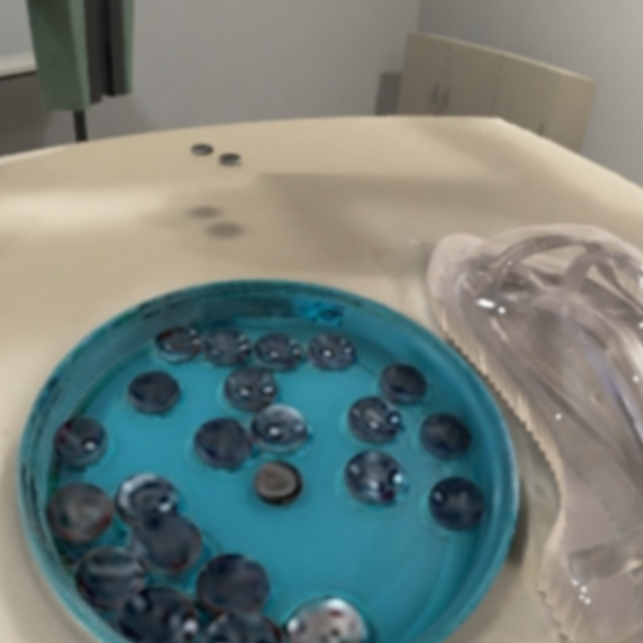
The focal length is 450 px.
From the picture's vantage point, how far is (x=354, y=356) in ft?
0.401

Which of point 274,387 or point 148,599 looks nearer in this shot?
point 148,599

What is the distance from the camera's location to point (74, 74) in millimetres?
124

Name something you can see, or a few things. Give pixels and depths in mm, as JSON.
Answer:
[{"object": "black button", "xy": [445, 507], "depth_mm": 89}]

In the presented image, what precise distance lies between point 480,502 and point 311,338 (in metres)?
0.064

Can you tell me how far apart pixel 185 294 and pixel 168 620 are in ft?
0.267

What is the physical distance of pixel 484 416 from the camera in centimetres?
10.0

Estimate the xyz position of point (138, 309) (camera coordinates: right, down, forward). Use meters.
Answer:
(-0.046, -0.002, 0.109)

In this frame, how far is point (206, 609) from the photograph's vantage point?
6.7 cm

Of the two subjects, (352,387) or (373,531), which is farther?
(352,387)

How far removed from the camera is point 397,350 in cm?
12.5

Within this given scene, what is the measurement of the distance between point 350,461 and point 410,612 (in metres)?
0.035

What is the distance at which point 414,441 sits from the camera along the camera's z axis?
105 millimetres

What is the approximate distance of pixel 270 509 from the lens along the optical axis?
0.087 metres

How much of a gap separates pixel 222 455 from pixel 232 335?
0.039 metres

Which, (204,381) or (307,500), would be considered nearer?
(307,500)

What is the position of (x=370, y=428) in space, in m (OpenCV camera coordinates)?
(0.012, 0.025, 0.104)

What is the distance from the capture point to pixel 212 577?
0.234 ft
